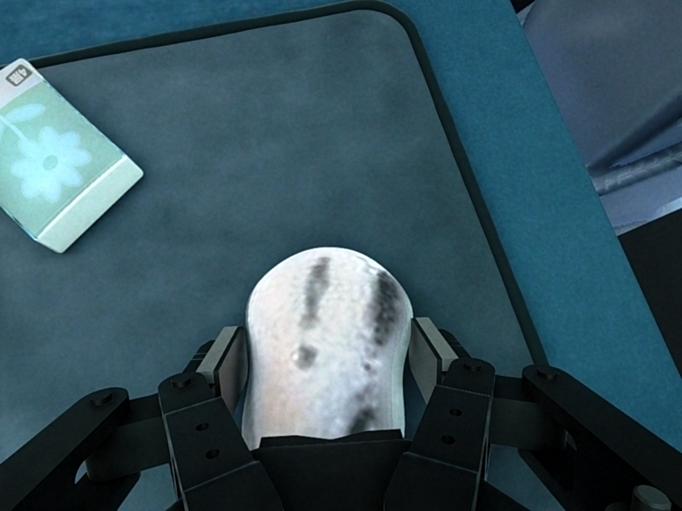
> what depth is the spot at column 298, row 449 at
Answer in a sentence.
The spot at column 298, row 449 is at a depth of 3.1 inches.
> How far is the spot at column 350, row 193 away from the green tissue pack at column 68, row 182? Answer in a sentence.
A straight line from the spot at column 350, row 193 to the green tissue pack at column 68, row 182 would be 5.0 inches long.
> How much distance separates the camera from the green tissue pack at column 68, row 182? Answer in a sentence.
From where the picture was taken, the green tissue pack at column 68, row 182 is about 6.5 inches away.
> Determine whether the spot at column 134, row 53 is positioned farther from the camera than the spot at column 18, row 257. True or false?
true
> Which would the camera see as farther away: the spot at column 404, row 91 or the spot at column 20, row 438? Answer in a sentence.
Of the spot at column 404, row 91 and the spot at column 20, row 438, the one farther from the camera is the spot at column 404, row 91.
> From the spot at column 404, row 91, how far is the spot at column 298, row 449? Answer in a sentence.
The straight-line distance between the spot at column 404, row 91 and the spot at column 298, row 449 is 7.3 inches.
> Please report the distance between the lens and the spot at column 352, row 77. Answer in a sentence.
The estimated depth of the spot at column 352, row 77 from the camera is 8.1 inches.
